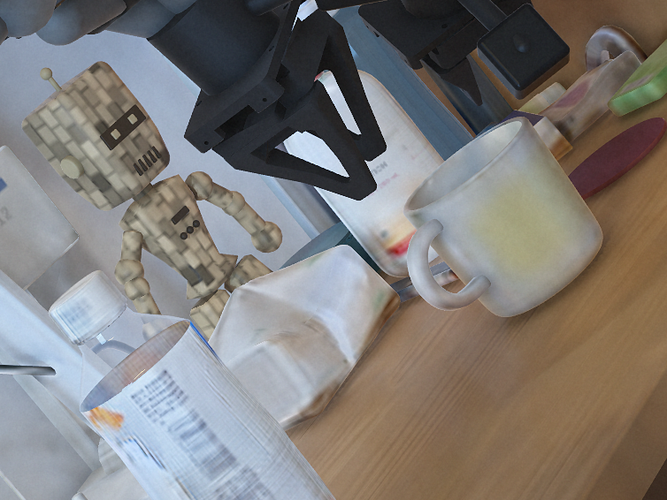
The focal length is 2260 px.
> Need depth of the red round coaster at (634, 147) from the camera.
1.39 m
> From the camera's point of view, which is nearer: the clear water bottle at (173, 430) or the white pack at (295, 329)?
The clear water bottle
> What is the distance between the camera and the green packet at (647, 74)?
1.48 m
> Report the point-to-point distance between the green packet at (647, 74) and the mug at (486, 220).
0.30 m
